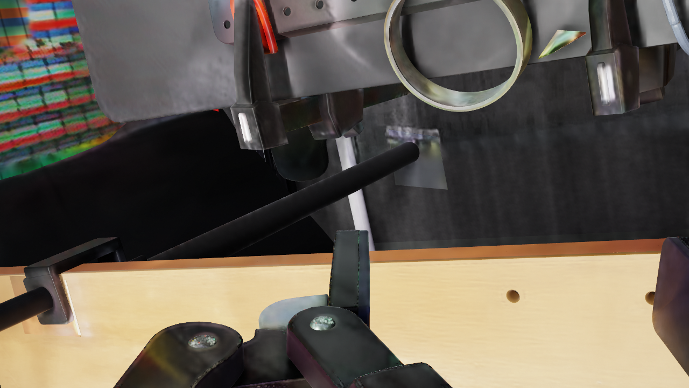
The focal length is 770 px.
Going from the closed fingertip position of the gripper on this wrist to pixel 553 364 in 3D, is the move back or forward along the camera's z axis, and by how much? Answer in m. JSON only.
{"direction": "forward", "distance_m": 0.299}

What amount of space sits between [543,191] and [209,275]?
0.874 metres

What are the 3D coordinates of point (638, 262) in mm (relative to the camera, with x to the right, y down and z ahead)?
(163, 38, 427)

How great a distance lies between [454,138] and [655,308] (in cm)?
125.0

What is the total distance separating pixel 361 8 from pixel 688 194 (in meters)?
0.924

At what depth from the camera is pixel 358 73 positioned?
506 mm

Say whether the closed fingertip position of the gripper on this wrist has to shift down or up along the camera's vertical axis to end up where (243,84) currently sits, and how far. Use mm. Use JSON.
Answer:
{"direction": "up", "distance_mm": 86}

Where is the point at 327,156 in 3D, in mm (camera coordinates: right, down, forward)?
(-31, -69, 1393)

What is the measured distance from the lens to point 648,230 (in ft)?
4.160

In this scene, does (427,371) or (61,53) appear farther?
(61,53)

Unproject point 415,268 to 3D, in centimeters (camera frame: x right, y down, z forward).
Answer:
(4.6, 4.8, 50.1)

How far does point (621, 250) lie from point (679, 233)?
89.6 centimetres

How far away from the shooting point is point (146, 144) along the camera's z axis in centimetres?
125.3

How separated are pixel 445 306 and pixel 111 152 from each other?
81.1 centimetres

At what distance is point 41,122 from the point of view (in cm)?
113.0

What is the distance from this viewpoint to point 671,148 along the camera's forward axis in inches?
47.96

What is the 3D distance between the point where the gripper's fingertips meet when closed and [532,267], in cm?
30.1

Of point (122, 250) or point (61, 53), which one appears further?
point (61, 53)

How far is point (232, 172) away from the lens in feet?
4.393

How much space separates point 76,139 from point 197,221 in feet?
0.726

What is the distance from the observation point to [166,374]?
0.105 meters

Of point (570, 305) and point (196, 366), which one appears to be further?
point (570, 305)

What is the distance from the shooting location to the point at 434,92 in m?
0.470

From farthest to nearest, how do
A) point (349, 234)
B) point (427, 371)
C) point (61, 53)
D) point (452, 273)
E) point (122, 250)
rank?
point (61, 53)
point (122, 250)
point (452, 273)
point (349, 234)
point (427, 371)

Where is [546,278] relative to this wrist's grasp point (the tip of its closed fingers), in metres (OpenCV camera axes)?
(0.083, 0.035, 0.287)

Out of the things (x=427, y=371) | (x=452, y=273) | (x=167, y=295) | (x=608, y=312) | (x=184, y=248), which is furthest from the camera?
(x=184, y=248)

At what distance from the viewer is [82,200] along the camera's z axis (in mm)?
1073
